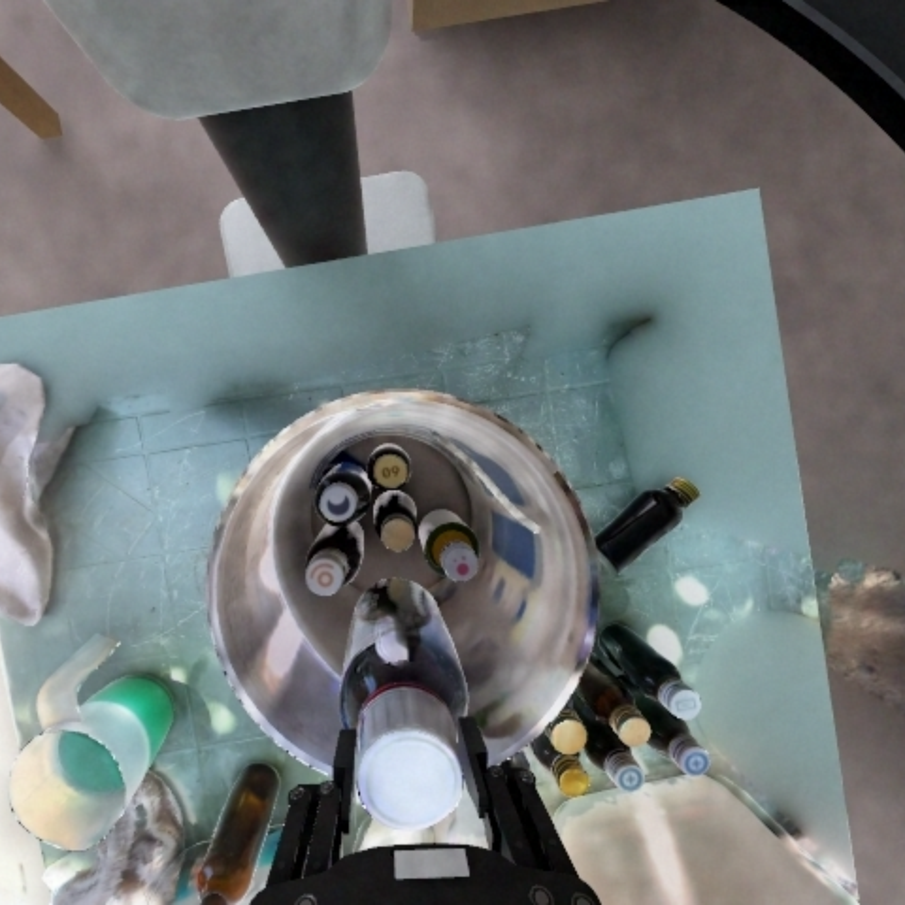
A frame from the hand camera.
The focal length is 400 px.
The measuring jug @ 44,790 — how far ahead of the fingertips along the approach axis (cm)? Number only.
20.4

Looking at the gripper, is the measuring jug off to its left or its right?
left

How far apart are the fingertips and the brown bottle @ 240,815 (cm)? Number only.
34.4

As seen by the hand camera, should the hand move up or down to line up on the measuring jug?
down

